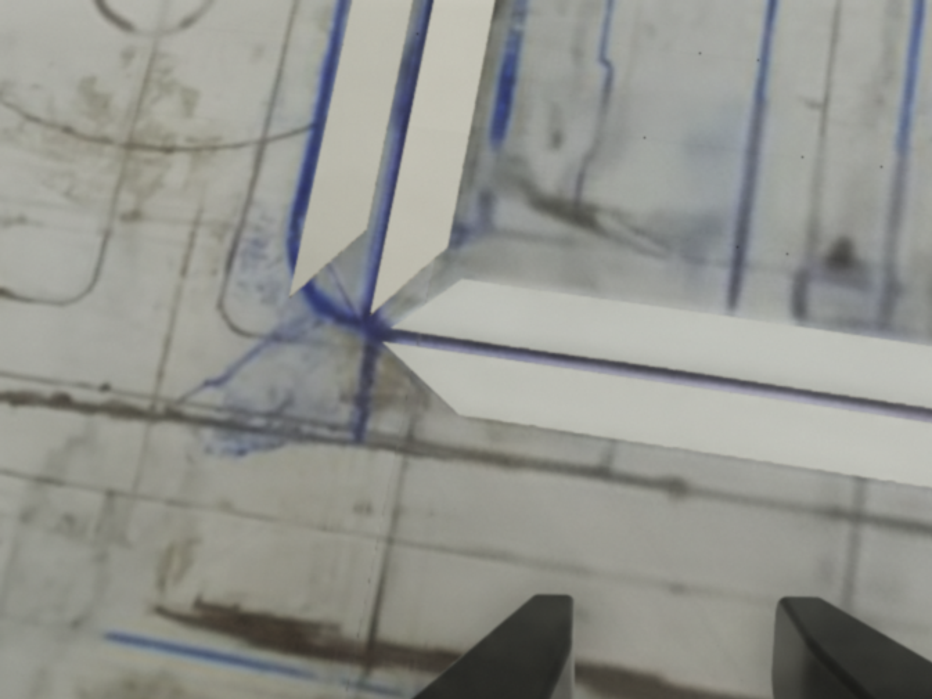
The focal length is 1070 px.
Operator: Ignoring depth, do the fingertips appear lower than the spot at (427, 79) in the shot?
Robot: yes
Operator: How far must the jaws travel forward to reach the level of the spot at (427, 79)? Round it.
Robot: roughly 7 cm
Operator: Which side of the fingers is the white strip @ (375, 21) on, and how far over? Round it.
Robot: 4 cm to the left
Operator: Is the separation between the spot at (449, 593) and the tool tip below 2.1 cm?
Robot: no
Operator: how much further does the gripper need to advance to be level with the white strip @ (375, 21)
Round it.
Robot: roughly 7 cm
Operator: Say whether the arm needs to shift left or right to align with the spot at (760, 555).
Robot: right
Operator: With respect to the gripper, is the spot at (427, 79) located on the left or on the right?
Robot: left
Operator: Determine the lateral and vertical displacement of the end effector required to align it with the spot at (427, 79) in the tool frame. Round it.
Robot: 3 cm to the left / 5 cm up
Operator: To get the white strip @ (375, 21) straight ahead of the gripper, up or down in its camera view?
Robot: up
